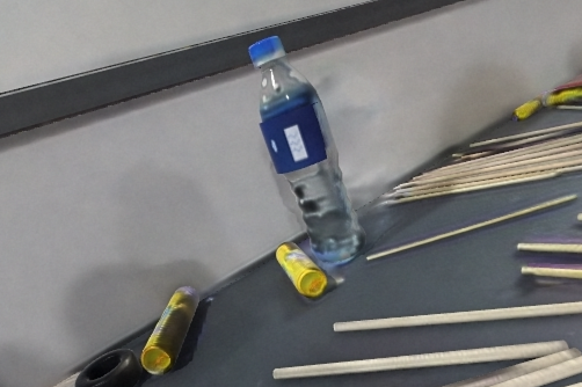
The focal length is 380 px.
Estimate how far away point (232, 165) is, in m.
0.46
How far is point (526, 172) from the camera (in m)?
0.45
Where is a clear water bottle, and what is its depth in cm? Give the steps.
Location: (302, 137)
Edge pixels: (273, 61), (339, 261)
Size in pixels = sqrt((339 - 273)**2 + (261 - 61)**2) = 211 px
Real size ~ 20.7 cm
Depth = focal length * real size / size in pixels = 380 * 20.7 / 211 = 37.3 cm
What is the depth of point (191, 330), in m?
0.37
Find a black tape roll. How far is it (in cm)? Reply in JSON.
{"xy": [123, 370], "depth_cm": 30.7}
